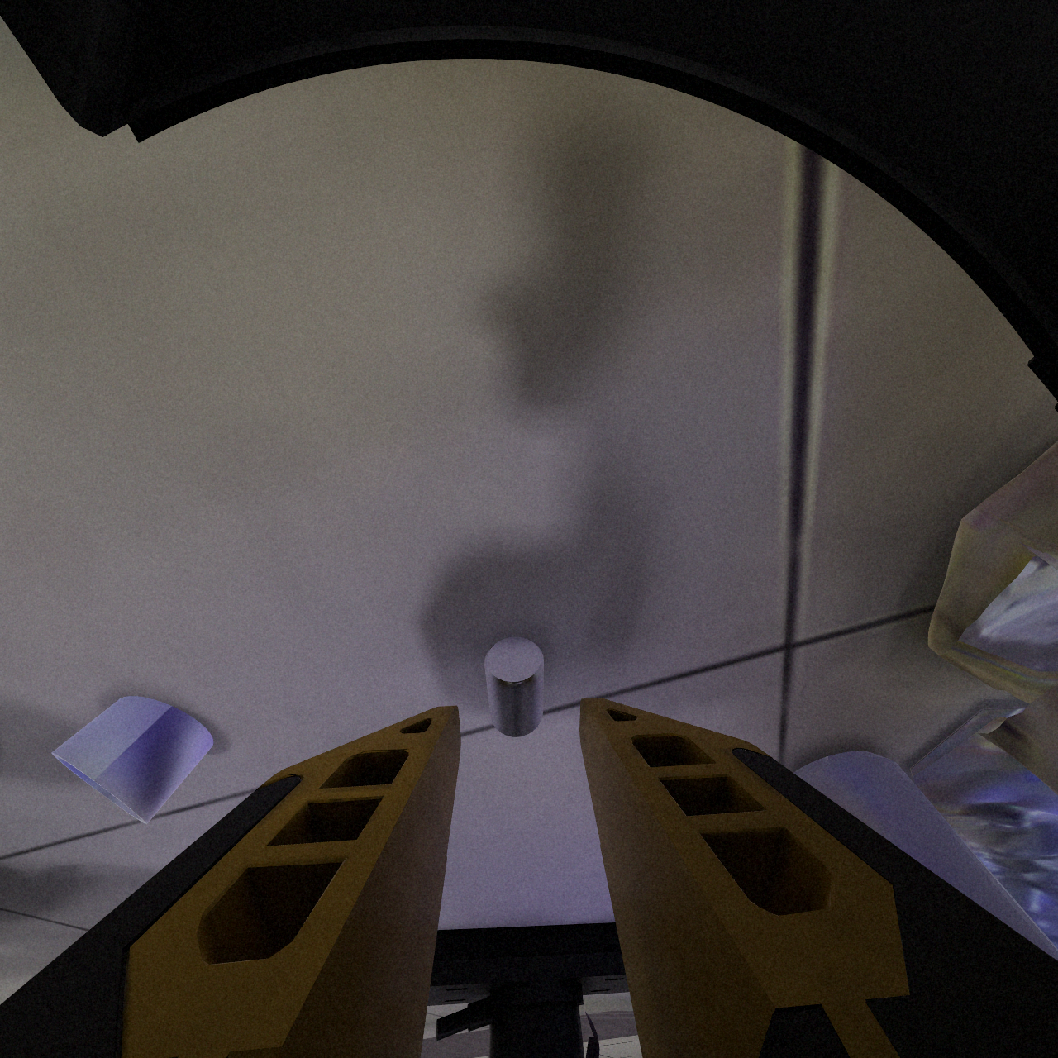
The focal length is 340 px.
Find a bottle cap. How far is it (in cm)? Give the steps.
Position in the image: (118, 749)
Edge pixels: (98, 715), (180, 784)
Apparent size = √((180 - 98)² + (784 - 715)²) = 107 px
Real size ≈ 3.1 cm
Depth = focal length · real size / apparent size = 340 · 3.1 / 107 = 9.9 cm
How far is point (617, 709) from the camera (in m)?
0.08
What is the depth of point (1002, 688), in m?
0.11
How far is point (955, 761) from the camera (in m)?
0.14
